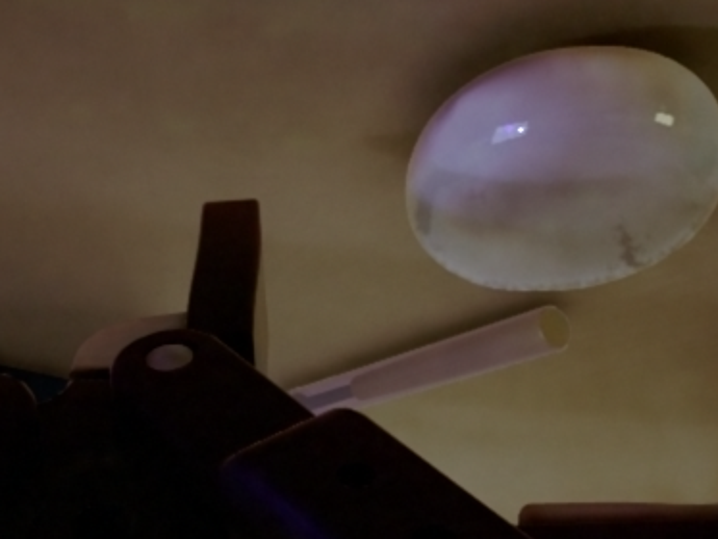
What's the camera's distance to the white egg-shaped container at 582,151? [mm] 136 millimetres
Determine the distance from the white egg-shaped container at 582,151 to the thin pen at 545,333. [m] 0.130 metres
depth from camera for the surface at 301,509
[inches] 3.5 inches
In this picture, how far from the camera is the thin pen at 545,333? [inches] 10.3 inches
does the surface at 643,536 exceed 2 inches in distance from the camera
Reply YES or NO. YES
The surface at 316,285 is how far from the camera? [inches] 9.6 inches
